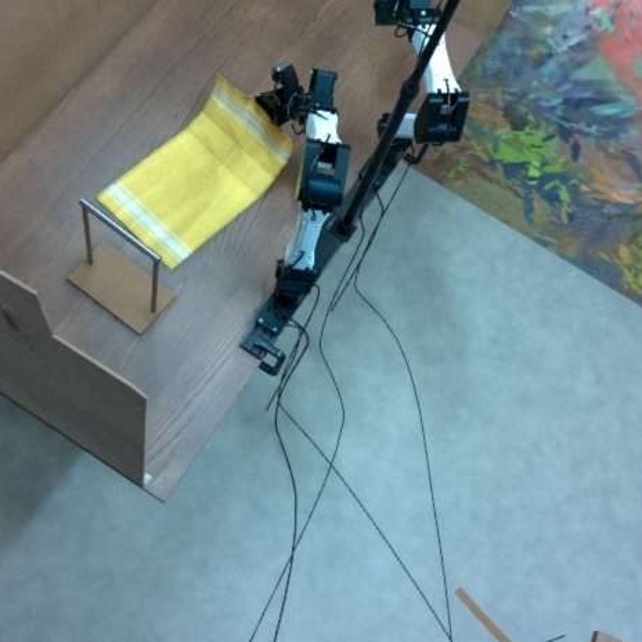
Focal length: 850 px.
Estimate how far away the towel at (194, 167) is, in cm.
224.7
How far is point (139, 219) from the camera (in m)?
2.077
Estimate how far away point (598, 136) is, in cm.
256.7
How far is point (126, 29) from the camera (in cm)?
226.7
